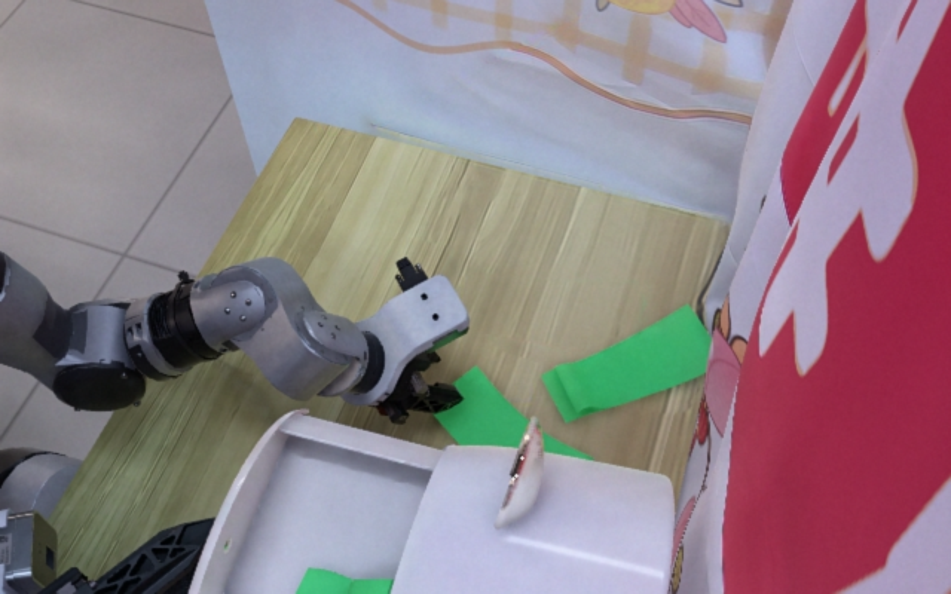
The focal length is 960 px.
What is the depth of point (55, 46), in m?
2.16
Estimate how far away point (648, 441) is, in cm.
82.6
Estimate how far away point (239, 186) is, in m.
1.94
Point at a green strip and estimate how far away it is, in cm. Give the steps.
Pixel: (676, 348)
Edges: (555, 404), (708, 332)
Span in the image = √((708 − 555)² + (404 − 332)²) = 169 px
True span ≈ 15.9 cm
Depth = focal length × true span / span in the image = 960 × 15.9 / 169 = 90.3 cm
